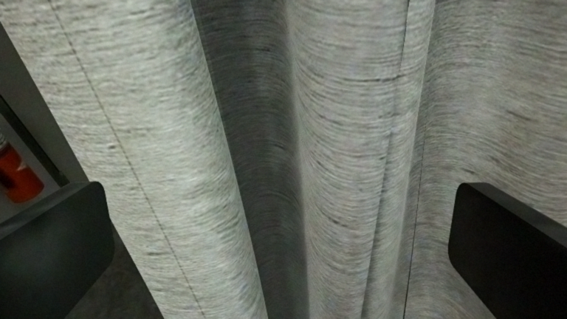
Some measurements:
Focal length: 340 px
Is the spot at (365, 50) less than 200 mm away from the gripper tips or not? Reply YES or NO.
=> YES.
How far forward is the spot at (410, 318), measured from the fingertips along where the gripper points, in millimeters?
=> 255
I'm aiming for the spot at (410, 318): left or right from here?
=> right
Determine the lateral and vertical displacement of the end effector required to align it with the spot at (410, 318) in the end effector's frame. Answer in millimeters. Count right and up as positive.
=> 154, -265
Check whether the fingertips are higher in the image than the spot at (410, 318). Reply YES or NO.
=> YES.
